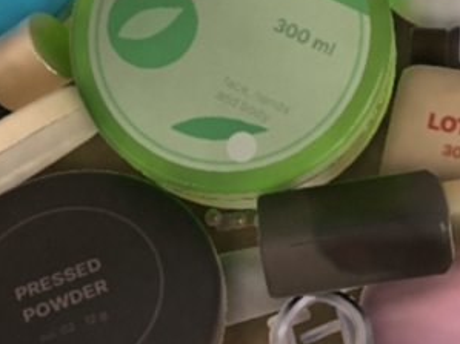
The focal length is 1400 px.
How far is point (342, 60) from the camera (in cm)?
41.6
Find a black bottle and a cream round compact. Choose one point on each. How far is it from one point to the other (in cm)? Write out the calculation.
Black bottle: pixel (311, 254), depth: about 39.9 cm
Cream round compact: pixel (11, 138), depth: about 39.4 cm
Offset in the image plane: about 9.1 cm
Depth offset = 39.9 - 39.4 = 0.5 cm
Distance = sqrt(offset in the image plane^2 + depth offset^2) = sqrt(9.1^2 + 0.5^2) = 9.1 cm
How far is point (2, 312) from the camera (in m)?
0.411
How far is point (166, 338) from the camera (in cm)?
40.0
